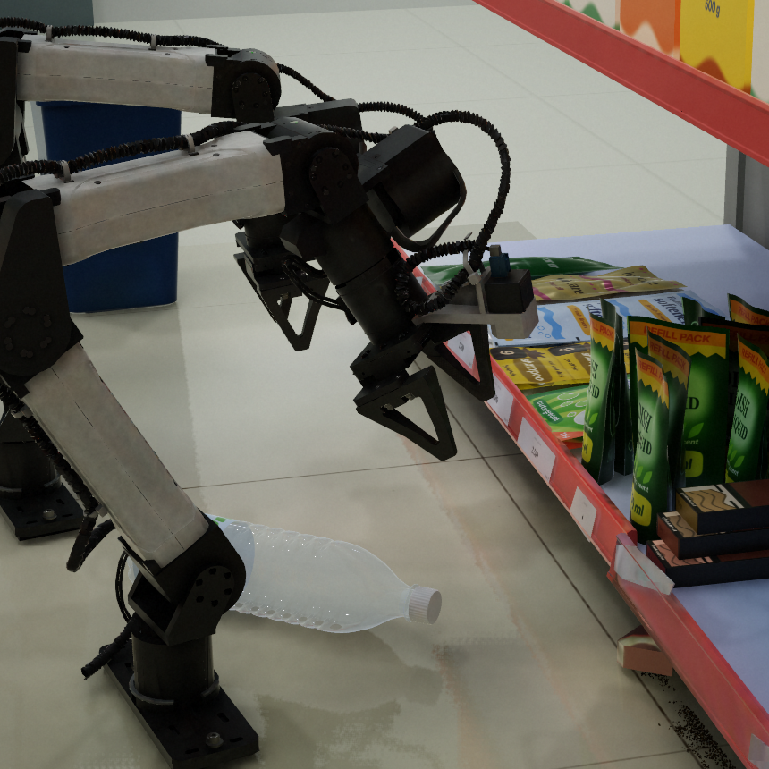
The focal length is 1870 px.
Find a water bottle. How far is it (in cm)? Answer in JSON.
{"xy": [333, 587], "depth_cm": 156.8}
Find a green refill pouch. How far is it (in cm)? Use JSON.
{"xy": [603, 356], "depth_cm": 160.7}
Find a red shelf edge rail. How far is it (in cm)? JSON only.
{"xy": [616, 524], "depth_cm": 153.3}
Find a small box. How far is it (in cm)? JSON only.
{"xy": [749, 512], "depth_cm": 145.4}
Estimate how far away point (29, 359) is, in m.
1.29
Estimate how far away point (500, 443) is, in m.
2.02
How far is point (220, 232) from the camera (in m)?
2.83
